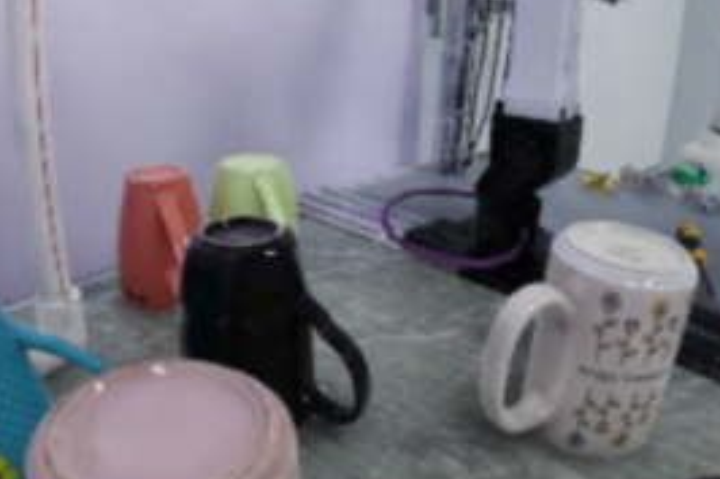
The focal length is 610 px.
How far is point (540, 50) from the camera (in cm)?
46.9
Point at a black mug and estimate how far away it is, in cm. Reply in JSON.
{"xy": [242, 280], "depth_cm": 29.7}
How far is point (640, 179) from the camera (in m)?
0.92
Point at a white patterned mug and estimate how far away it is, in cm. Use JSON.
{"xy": [629, 312], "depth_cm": 29.8}
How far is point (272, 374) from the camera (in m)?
0.32
